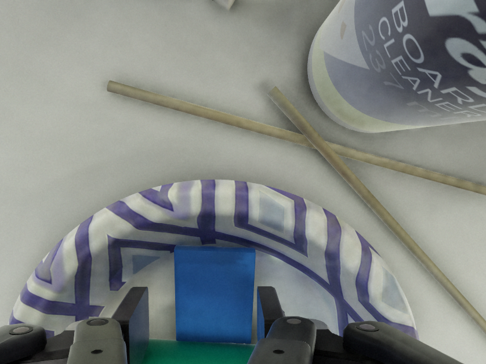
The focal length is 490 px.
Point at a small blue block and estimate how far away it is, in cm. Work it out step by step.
Location: (199, 310)
Edges: (175, 292), (253, 295)
Apparent size = √((253 - 175)² + (295 - 292)²) = 78 px
Physical size ≈ 2.9 cm
Depth = focal length · physical size / apparent size = 490 · 2.9 / 78 = 18.2 cm
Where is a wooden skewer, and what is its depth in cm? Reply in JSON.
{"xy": [394, 225], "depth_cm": 19.2}
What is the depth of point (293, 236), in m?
0.17
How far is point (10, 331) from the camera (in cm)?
12.4
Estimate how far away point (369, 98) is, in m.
0.13
